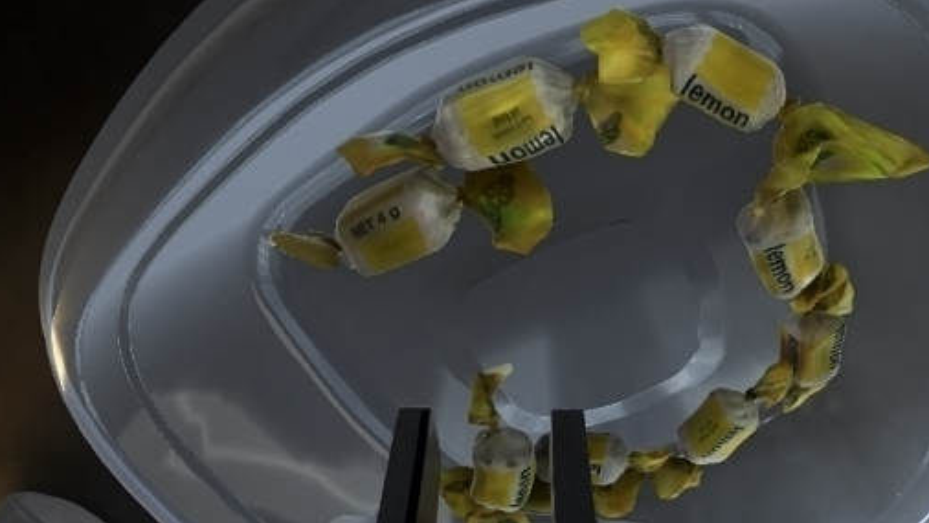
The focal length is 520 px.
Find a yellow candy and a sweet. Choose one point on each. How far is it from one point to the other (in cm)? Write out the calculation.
Yellow candy: at (509, 199), depth ≈ 9.2 cm
Sweet: at (496, 450), depth ≈ 12.6 cm
Offset in the image plane ≈ 5.9 cm
Depth offset = 12.6 - 9.2 = 3.4 cm
Straight-line distance = sqrt(offset in the image plane^2 + depth offset^2) = sqrt(5.9^2 + 3.4^2) = 6.8 cm
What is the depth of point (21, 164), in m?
0.096
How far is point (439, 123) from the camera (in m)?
0.083
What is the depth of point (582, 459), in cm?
9.2
